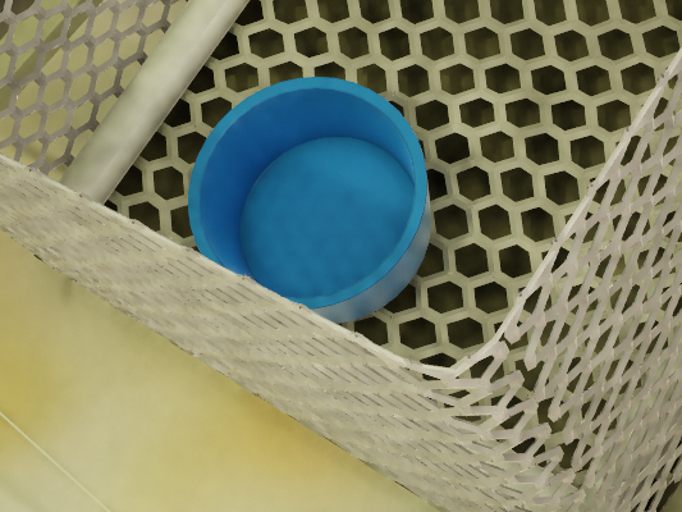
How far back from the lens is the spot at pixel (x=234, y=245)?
1.29 m.
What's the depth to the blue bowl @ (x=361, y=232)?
1.29 m.
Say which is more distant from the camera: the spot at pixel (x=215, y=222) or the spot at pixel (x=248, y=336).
The spot at pixel (x=215, y=222).
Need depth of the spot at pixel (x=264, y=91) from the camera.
1.27 m.
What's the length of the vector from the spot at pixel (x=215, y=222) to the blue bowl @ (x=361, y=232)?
0.07 m.
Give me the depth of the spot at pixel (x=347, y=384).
1.01 m.
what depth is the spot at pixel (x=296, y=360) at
1.03 m.
